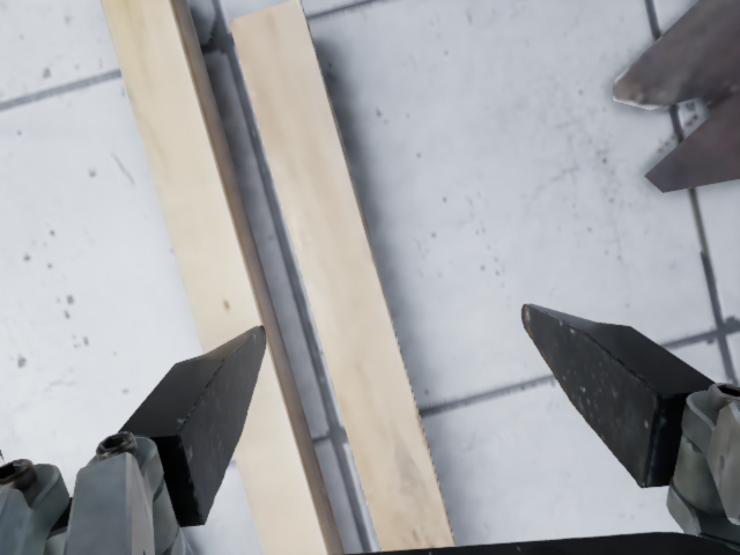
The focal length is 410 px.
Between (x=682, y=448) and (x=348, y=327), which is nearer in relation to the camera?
(x=682, y=448)

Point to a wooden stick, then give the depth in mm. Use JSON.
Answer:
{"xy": [397, 456], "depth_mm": 173}

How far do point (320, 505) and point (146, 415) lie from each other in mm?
140

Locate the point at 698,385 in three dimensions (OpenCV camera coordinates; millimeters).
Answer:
(58, 19, 71)

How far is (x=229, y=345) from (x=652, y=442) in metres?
0.094

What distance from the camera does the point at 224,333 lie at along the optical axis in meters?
0.173

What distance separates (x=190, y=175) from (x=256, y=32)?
0.064 m

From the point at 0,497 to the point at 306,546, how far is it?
16.1cm

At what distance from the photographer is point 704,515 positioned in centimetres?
6.5

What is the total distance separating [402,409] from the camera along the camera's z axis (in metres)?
0.172

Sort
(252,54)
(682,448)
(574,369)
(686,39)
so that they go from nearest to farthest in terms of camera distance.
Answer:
(682,448)
(574,369)
(252,54)
(686,39)

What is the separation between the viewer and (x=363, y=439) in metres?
0.173

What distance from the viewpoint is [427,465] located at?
0.173 meters

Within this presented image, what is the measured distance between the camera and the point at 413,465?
0.173 meters

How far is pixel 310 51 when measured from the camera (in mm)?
166

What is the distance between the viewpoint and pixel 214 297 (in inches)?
6.77

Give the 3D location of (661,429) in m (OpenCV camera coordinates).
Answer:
(0.052, 0.027, 0.072)

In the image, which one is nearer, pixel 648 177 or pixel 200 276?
pixel 200 276
